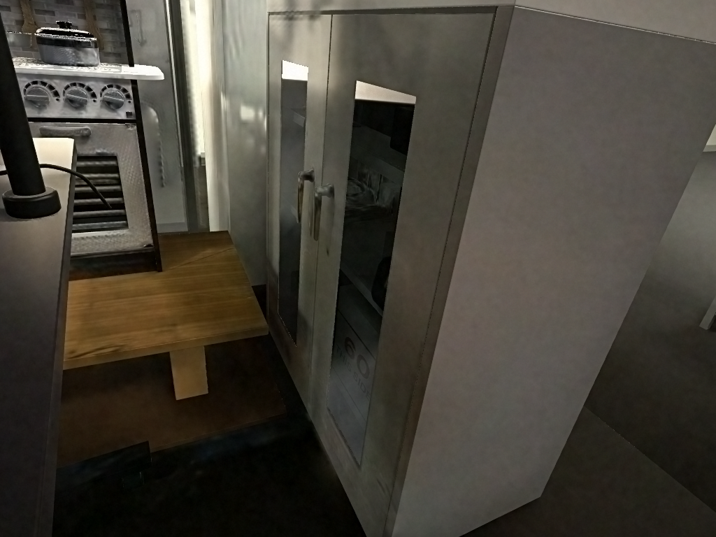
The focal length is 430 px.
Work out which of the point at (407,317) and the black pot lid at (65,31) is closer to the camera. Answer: point at (407,317)
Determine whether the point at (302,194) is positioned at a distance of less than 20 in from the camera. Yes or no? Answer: No.
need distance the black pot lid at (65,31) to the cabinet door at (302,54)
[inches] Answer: 21.5
